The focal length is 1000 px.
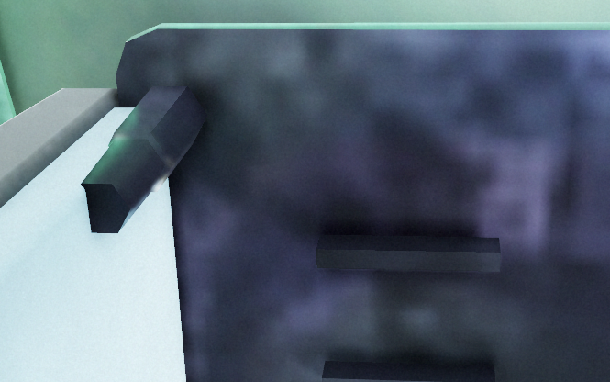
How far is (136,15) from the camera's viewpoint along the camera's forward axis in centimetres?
11.4

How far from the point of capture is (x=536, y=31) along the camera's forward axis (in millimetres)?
60

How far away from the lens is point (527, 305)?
6.7cm

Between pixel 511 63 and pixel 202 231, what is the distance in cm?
2.4

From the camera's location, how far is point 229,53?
63 mm

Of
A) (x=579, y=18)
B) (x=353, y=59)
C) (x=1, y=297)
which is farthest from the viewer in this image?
(x=579, y=18)

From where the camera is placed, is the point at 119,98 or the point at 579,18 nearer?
the point at 119,98

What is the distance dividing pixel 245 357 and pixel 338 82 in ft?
0.072

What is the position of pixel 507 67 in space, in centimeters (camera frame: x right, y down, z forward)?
(1.3, -0.8, 6.1)

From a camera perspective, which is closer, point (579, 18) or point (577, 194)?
point (577, 194)

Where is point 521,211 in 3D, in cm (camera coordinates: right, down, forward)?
(1.4, 0.1, 6.5)

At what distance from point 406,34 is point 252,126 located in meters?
0.012

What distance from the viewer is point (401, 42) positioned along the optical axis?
0.061 m

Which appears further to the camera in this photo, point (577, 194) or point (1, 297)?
point (577, 194)

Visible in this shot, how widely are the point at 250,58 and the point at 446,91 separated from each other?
0.013 metres

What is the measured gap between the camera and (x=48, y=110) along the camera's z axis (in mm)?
62

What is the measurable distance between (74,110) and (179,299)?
17 mm

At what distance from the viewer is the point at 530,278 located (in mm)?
67

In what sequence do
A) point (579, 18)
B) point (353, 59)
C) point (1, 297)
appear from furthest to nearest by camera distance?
point (579, 18)
point (353, 59)
point (1, 297)

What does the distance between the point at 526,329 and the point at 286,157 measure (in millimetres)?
20

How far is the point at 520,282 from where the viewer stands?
2.63 inches

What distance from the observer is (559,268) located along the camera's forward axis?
66 mm

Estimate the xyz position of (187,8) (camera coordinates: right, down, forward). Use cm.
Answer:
(-1.3, -2.1, 11.3)
